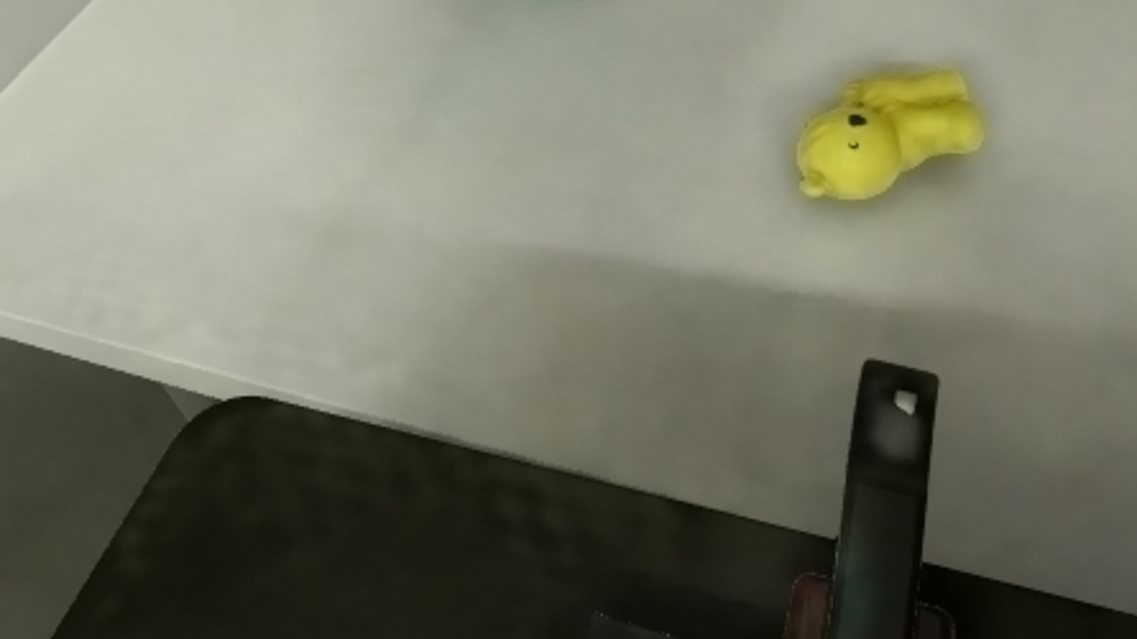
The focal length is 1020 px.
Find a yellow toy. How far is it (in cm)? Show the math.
Pixel: (852, 144)
Edge pixels: (800, 167), (965, 91)
Apparent size = √((965 − 800)² + (167 − 91)²) = 182 px
Real size ≈ 8.2 cm
Distance = focal length × real size ÷ apparent size = 1020 × 8.2 ÷ 182 = 46.0 cm
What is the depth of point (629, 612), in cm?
27.1
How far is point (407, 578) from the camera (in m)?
0.289
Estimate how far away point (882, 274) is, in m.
0.455
